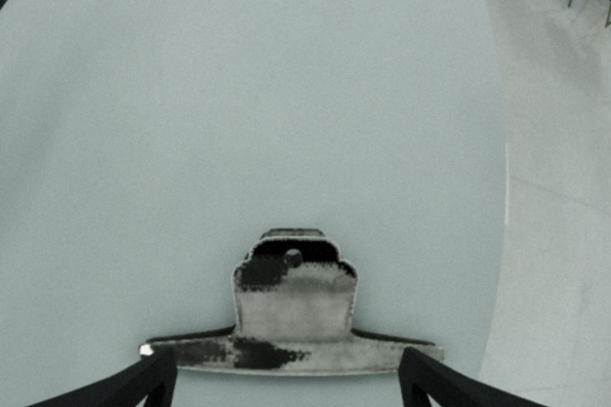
Query: Across and up/down, how far is pixel 275,254 from where the TCP is pointing?
Result: 0.5 centimetres left and 3.1 centimetres up should do it.
Query: What's nearer the fingertips, the silver metal clip at 305,332 or pixel 391,352?
Result: The silver metal clip at 305,332.
Query: You're trying to reach pixel 349,341. Move left or right?
Result: right
Query: How far must you still advance to be level with pixel 275,254?
Result: Estimated 3.5 centimetres.
Query: From the fingertips, how far forward (along the gripper axis) is pixel 349,341?
Result: Close to 3.8 centimetres.
